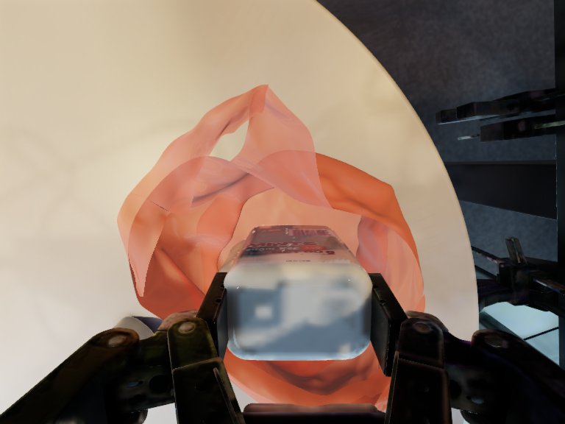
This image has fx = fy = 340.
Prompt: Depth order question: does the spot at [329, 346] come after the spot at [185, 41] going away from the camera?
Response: no

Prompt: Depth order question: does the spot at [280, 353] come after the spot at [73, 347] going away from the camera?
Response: no

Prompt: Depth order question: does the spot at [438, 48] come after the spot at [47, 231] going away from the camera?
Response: yes

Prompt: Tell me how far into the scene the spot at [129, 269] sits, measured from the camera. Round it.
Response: Approximately 36 cm.

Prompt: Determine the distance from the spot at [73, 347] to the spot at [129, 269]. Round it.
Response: I get 11 cm.

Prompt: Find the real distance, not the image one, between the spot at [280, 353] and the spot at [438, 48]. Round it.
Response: Roughly 151 cm.

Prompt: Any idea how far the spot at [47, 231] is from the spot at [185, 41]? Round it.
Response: About 24 cm apart.

